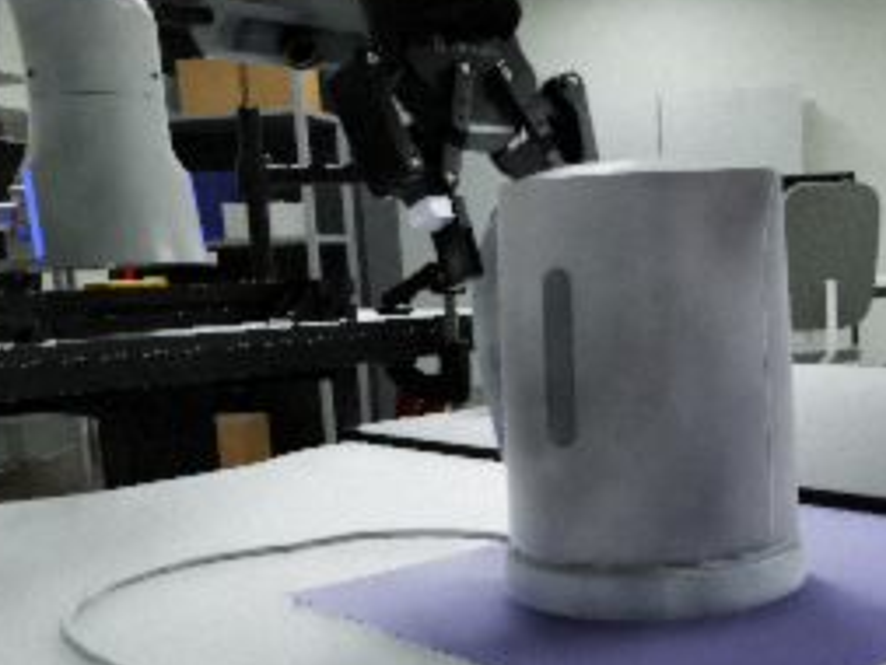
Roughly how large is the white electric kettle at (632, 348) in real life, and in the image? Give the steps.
Real span ≈ 16.0 cm
Edges: (622, 161), (645, 570)
Span in pixels = √((645 − 622)² + (570 − 161)²) = 410 px
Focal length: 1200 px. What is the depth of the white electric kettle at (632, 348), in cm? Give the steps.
Distance from the camera = focal length × real span / span in pixels = 1200 × 16.0 / 410 = 46.8 cm
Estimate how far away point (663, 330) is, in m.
0.467
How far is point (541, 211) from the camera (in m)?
0.474
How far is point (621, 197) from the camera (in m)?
0.459
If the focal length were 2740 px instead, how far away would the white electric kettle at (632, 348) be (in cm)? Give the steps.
Distance from the camera = focal length × real span / span in pixels = 2740 × 16.0 / 410 = 106.9 cm
